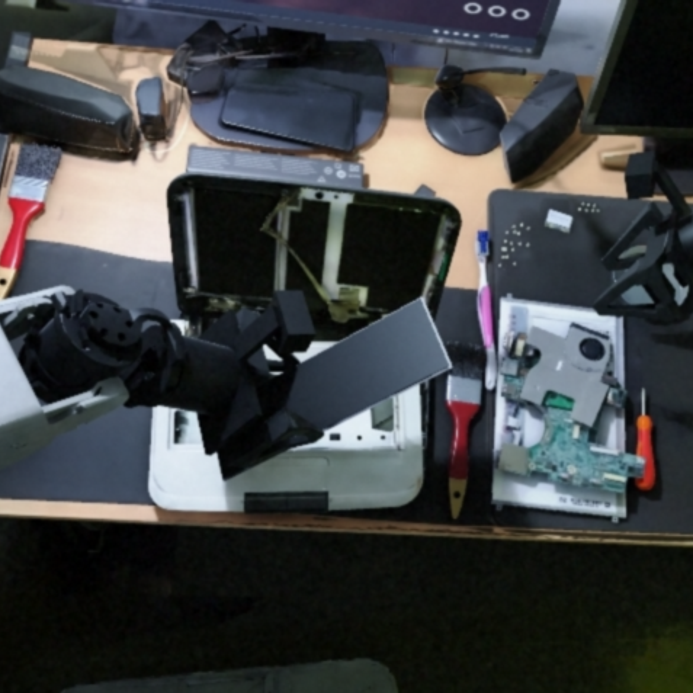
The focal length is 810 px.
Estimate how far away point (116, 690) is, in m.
1.159
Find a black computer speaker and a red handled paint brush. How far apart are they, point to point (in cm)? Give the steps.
Black computer speaker: pixel (562, 98), depth: about 96.0 cm
Red handled paint brush: pixel (29, 198), depth: about 87.9 cm
Gap across the image: about 60.7 cm
Depth gap = 96.0 - 87.9 = 8.1 cm
Straight-line distance = sqrt(gap across the image^2 + depth gap^2) = sqrt(60.7^2 + 8.1^2) = 61.2 cm
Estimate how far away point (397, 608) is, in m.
1.484
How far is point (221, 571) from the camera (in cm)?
146.6
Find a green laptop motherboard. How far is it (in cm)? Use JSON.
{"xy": [568, 408], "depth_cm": 87.2}
